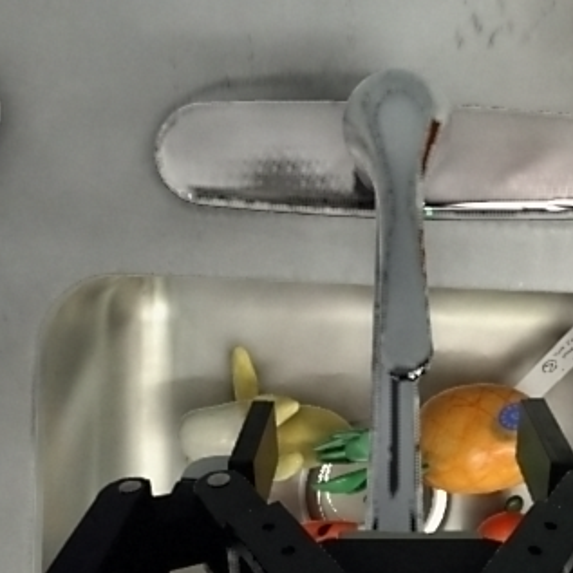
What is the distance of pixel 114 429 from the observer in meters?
0.51

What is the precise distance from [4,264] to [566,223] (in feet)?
1.02

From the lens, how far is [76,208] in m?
0.39

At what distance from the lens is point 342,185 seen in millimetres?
355

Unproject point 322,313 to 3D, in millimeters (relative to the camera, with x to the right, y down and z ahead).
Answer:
(32, 23, 514)

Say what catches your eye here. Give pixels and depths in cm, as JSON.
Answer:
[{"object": "faucet", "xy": [398, 116], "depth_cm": 24.6}]

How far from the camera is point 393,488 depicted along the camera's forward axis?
0.21m

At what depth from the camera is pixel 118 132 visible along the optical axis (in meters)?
0.39

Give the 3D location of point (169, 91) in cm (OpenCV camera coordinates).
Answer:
(-6.1, -10.5, 38.4)

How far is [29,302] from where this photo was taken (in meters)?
0.39

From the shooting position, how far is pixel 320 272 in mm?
366

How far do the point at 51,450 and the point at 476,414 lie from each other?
0.889ft

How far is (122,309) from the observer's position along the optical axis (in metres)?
0.52
